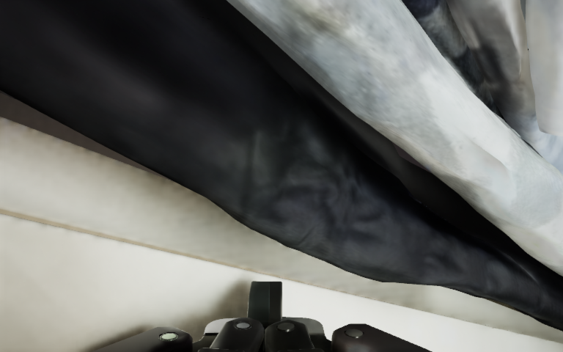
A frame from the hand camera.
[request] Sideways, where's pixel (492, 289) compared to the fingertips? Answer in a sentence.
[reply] The lateral offset of pixel (492, 289) from the gripper fingertips is 11.1 centimetres right.
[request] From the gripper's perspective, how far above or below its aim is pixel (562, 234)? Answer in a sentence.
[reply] In the wrist view, the vertical jog that puts the tool tip in line with pixel (562, 234) is 2.0 centimetres up.
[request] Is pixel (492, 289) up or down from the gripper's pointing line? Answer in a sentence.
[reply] In gripper coordinates, pointing straight at pixel (492, 289) requires the gripper to move down.
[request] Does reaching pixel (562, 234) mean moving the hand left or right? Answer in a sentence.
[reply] Measured against the claw, pixel (562, 234) lies right.
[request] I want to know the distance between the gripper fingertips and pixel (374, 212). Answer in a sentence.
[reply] The separation between the fingertips and pixel (374, 212) measures 6.3 centimetres.
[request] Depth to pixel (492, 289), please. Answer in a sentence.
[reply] Pixel (492, 289) lies at roughly 29.9 centimetres from the camera.
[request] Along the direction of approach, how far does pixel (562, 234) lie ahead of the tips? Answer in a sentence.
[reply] The gripper's remaining advance to be level with pixel (562, 234) is 2.0 centimetres.
